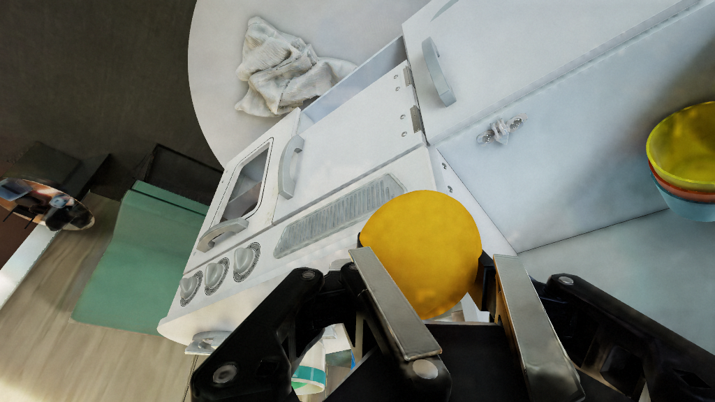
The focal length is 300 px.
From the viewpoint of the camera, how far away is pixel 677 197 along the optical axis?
0.277 meters

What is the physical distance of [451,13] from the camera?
40.6 cm

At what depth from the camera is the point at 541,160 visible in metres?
0.320

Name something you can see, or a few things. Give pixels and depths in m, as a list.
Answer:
- blue cup (697, 209): 0.283 m
- orange cup (679, 193): 0.273 m
- white cloth (281, 58): 0.558 m

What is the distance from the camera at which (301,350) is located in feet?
0.357

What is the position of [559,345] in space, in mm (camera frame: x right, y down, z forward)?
(48, 34, 72)

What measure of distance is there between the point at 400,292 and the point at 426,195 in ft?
0.209

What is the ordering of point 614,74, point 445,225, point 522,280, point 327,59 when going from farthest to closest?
point 327,59 > point 614,74 > point 445,225 > point 522,280

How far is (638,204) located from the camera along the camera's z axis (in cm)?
37.6

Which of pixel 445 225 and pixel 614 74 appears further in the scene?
pixel 614 74

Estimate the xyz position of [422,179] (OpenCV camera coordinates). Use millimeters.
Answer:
(62, -21, 284)

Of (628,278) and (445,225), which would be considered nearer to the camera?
(445,225)

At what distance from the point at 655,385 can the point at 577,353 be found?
0.039 meters

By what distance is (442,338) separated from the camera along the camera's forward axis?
88 millimetres

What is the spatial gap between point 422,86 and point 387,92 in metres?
0.062

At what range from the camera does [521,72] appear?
27.2cm

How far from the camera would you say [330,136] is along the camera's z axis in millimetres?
449

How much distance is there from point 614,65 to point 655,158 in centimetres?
11.7
